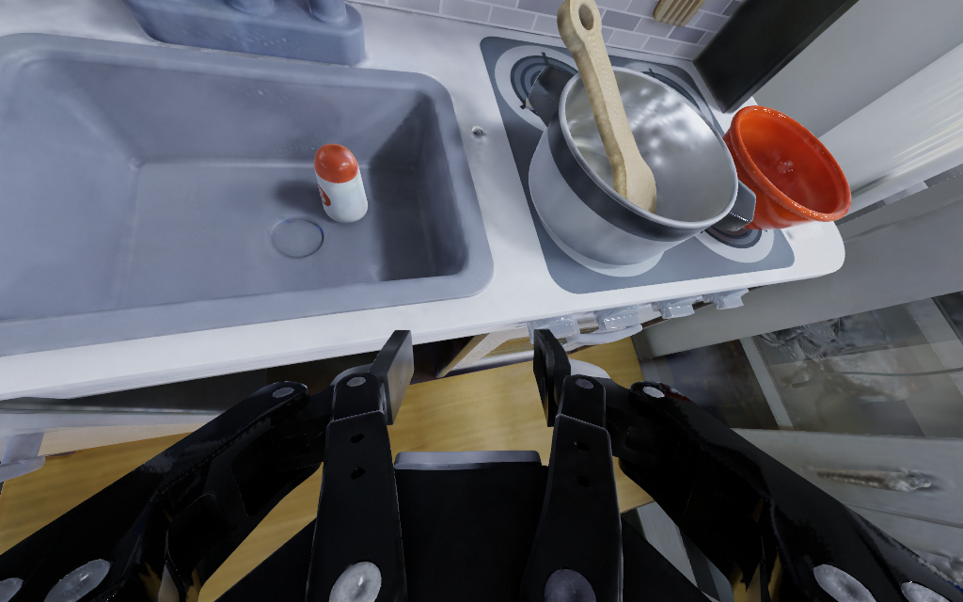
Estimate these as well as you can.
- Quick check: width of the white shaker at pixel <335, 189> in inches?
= 1.2
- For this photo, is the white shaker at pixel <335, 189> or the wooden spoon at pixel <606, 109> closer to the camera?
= wooden spoon
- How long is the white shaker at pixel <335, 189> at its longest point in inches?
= 2.4
